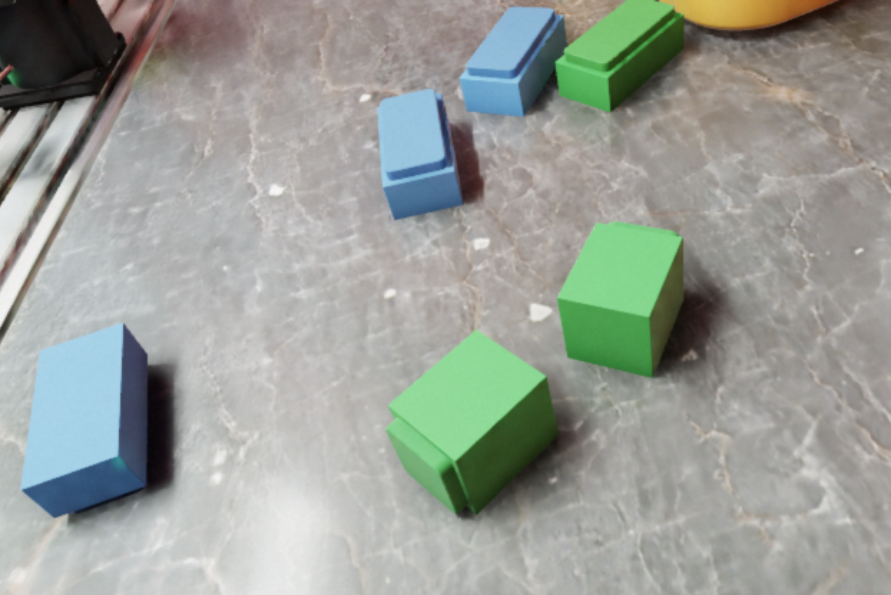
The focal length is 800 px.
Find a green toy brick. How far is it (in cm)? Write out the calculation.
Location: (605, 321)
Opposite edges: (604, 366), (637, 225)
Size in pixels = sqrt((637 - 604)^2 + (366 - 225)^2) = 145 px
True size ≈ 5.1 cm
Distance = focal length * true size / size in pixels = 800 * 5.1 / 145 = 28.1 cm
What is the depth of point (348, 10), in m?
0.505
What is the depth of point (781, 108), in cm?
36.6
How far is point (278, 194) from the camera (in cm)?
38.4
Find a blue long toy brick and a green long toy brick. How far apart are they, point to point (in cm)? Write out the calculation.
Blue long toy brick: pixel (484, 81), depth ≈ 38.7 cm
Green long toy brick: pixel (605, 68), depth ≈ 37.3 cm
Gap in the image plane ≈ 5.6 cm
Depth gap = 38.7 - 37.3 = 1.4 cm
Straight-line distance = sqrt(gap in the image plane^2 + depth gap^2) = sqrt(5.6^2 + 1.4^2) = 5.8 cm
